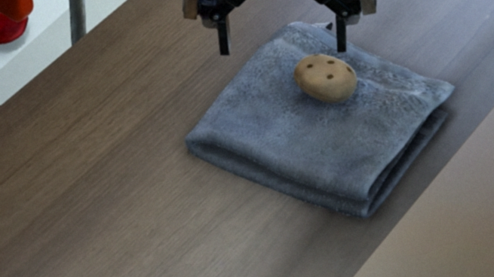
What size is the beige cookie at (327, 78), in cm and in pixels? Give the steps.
Actual size ≈ 5.1 cm
Edge pixels: (297, 64), (353, 91)
Size in the image = sqrt((353 - 297)^2 + (91 - 64)^2) = 62 px
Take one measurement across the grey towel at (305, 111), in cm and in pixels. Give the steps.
Actual size ≈ 16.7 cm
Edge pixels: (234, 75), (409, 165)
Size in the image = sqrt((409 - 234)^2 + (165 - 75)^2) = 197 px
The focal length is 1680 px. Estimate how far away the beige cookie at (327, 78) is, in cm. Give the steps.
Depth = focal length * actual size / size in the image = 1680 * 5.1 / 62 = 138.2 cm
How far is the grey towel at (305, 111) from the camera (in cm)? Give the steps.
Depth = focal length * actual size / size in the image = 1680 * 16.7 / 197 = 142.4 cm
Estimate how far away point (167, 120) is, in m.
1.389
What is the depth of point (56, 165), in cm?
133.8
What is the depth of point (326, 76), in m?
1.367
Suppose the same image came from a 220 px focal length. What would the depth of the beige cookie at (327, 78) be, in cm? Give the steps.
Depth = focal length * actual size / size in the image = 220 * 5.1 / 62 = 18.1 cm
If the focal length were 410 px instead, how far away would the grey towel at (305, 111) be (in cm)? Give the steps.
Depth = focal length * actual size / size in the image = 410 * 16.7 / 197 = 34.8 cm
